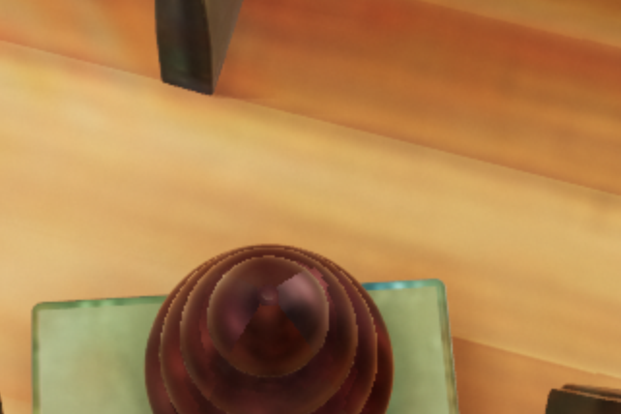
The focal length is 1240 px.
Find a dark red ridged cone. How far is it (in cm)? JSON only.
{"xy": [254, 368], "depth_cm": 13.4}
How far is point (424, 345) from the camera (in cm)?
17.8
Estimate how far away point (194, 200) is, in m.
0.21
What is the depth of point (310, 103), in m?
0.22
